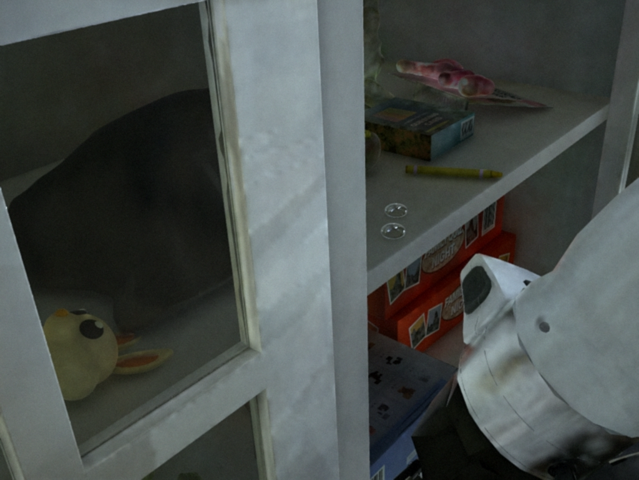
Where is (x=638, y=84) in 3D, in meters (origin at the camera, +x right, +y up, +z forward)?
(0.360, 0.175, 0.780)

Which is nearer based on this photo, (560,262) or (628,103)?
(560,262)

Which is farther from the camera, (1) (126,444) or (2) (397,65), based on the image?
(2) (397,65)

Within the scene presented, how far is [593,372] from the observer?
29.5cm

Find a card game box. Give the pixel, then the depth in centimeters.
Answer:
(402, 129), 68.8 centimeters

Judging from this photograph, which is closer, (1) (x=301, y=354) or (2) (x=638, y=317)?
(2) (x=638, y=317)

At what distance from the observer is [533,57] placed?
2.861ft

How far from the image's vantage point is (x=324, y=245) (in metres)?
0.393

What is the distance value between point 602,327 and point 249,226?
0.167m

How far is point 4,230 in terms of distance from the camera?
0.247 meters

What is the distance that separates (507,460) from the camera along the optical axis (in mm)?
341

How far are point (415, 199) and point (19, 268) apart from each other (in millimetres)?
410

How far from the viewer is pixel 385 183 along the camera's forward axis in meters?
0.645

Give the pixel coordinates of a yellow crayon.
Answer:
(444,171)

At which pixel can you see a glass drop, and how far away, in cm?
(395, 228), 55.0 cm

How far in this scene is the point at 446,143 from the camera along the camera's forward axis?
698mm

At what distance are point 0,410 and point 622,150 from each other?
0.750m

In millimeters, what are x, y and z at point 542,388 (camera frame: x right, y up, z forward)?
(99, -66, 307)

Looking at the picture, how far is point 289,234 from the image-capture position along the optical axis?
367 millimetres
